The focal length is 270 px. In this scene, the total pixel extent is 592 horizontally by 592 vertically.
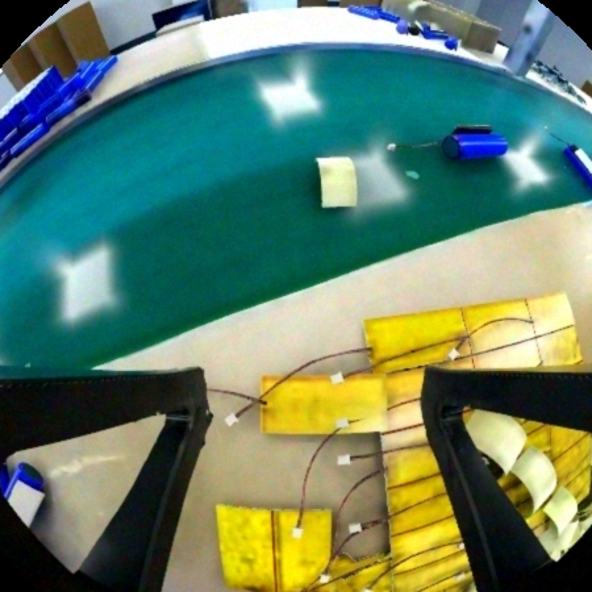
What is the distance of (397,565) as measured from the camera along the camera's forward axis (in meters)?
0.063

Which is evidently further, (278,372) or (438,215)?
(438,215)

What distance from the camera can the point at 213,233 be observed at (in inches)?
5.28

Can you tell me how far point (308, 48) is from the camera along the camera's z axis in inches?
8.79

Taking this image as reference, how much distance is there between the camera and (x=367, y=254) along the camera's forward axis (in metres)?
0.129

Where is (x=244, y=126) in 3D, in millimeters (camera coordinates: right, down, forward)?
(-38, -123, 165)

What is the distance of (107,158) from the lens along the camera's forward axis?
0.165 m

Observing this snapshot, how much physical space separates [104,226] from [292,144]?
0.443 feet

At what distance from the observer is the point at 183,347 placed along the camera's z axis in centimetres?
10.5

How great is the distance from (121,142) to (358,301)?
233 millimetres

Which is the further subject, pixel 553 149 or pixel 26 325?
pixel 553 149

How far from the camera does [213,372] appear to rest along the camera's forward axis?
10.1cm

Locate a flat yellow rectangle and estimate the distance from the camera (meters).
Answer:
(299, 413), 0.092 meters

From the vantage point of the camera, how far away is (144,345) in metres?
0.115

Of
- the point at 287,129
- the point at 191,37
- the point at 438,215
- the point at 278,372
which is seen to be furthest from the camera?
the point at 191,37

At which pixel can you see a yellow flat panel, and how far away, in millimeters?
[367,579], 64 millimeters

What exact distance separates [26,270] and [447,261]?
0.943 feet

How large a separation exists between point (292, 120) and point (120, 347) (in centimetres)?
18.5

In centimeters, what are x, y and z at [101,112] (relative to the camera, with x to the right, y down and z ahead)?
(-22.6, -21.6, 20.1)
